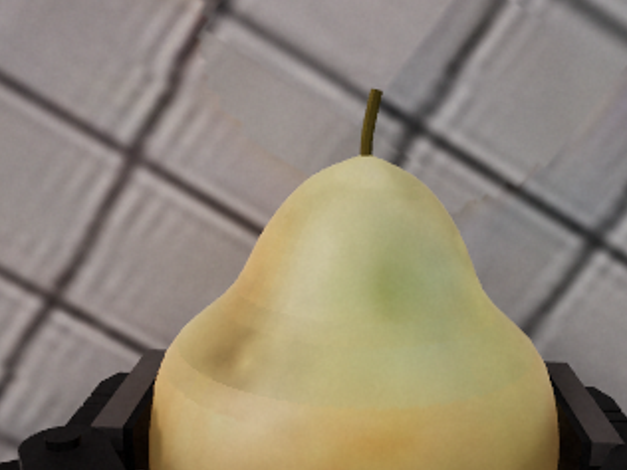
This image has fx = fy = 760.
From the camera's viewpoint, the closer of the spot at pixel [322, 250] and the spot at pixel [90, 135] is the spot at pixel [322, 250].
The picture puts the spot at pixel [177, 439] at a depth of 11.5 centimeters.
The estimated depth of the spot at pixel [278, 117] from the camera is 16.3 centimeters.
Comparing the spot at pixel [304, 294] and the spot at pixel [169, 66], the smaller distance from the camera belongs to the spot at pixel [304, 294].
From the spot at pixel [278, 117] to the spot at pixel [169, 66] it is 2.5 centimeters.
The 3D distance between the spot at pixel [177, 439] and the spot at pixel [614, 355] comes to 10.6 centimeters.
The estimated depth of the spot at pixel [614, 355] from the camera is 17.1 centimeters.
